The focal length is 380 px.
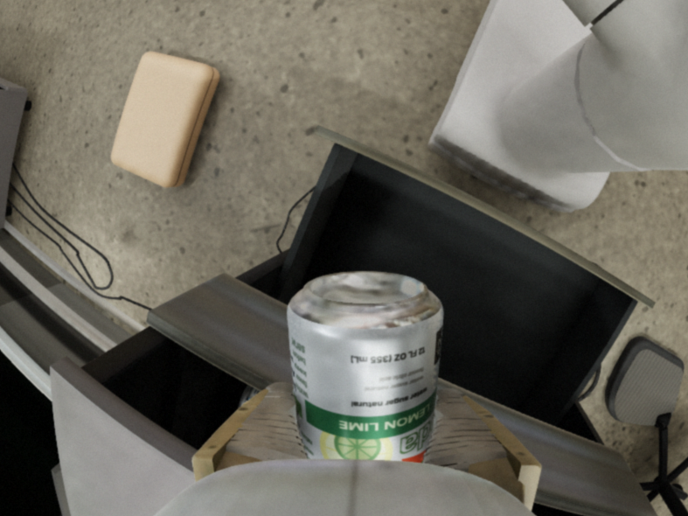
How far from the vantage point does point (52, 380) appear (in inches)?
8.02

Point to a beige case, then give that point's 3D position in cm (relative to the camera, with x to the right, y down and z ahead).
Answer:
[147,137], at (-54.9, -33.4, 94.1)

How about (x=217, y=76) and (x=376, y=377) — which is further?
(x=217, y=76)

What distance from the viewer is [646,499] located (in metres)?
0.291

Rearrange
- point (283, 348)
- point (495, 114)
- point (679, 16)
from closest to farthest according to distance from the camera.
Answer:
point (679, 16), point (283, 348), point (495, 114)

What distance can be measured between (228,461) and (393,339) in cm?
6.6

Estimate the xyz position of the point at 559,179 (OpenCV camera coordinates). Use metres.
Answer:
(0.403, -0.151, 0.637)

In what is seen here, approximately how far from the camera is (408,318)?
5.14 inches

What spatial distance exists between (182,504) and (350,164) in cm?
62.8

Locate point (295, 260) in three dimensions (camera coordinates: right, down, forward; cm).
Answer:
(-7.5, 0.3, 59.5)

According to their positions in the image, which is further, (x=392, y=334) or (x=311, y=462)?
(x=392, y=334)

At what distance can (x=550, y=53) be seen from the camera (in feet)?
1.933

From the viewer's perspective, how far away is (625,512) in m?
0.264

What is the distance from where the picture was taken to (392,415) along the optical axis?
133mm

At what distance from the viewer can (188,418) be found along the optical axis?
396mm

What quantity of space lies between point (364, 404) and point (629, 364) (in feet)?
3.626

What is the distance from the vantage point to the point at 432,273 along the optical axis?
67.5 cm

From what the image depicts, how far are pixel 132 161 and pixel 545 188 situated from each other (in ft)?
3.448
